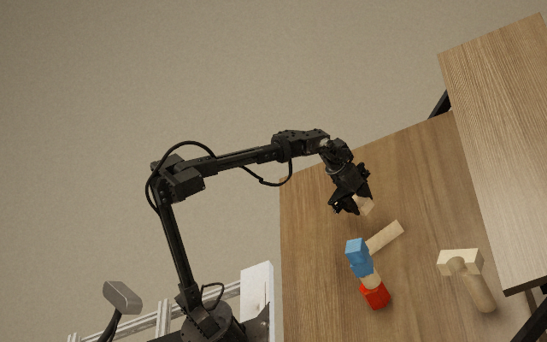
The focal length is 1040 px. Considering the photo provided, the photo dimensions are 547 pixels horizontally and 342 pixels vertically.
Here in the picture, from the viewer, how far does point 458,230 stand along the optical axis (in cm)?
177.7

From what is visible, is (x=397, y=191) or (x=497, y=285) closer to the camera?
(x=497, y=285)

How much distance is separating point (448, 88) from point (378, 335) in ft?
1.545

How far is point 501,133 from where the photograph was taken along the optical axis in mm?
1698

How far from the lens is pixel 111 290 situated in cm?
149.3

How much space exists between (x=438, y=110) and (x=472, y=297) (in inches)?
20.89

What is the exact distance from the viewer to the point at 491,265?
1683 mm

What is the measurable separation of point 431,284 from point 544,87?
1.247 feet

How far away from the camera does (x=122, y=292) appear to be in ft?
4.826

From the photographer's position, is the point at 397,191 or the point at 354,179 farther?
the point at 397,191

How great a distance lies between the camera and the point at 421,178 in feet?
6.304

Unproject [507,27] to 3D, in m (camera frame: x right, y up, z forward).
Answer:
(0.430, 0.264, 1.908)

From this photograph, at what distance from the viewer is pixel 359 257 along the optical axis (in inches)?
65.60

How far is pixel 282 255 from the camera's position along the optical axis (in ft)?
6.379

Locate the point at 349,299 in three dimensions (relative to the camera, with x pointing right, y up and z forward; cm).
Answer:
(13.1, -22.0, 177.5)

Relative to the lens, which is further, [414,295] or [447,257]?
[414,295]

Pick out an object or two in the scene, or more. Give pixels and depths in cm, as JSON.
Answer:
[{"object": "wooden upright cylinder", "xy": [482, 293], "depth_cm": 158.7}, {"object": "blue block", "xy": [359, 273], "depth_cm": 169.1}, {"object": "short wooden cylinder", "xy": [375, 281], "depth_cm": 170.2}]

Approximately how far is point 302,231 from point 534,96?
51.0cm
